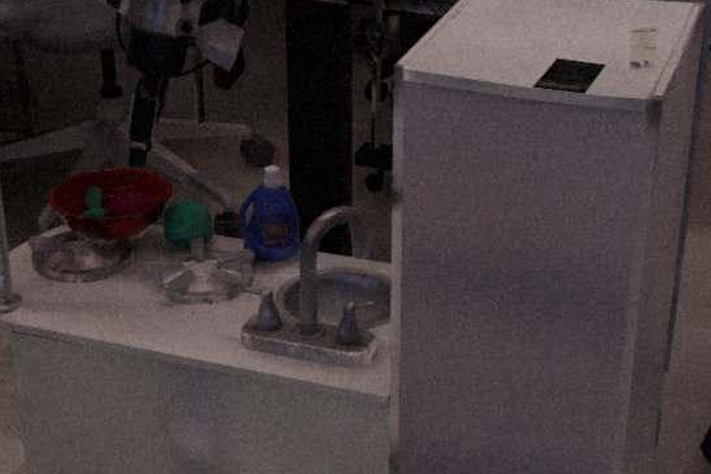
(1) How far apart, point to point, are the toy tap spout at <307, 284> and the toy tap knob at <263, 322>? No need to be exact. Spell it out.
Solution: eight centimetres
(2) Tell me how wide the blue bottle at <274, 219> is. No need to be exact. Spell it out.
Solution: seven centimetres
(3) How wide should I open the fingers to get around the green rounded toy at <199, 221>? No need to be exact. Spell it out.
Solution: six centimetres
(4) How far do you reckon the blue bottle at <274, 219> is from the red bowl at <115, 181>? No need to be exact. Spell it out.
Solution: twenty-five centimetres
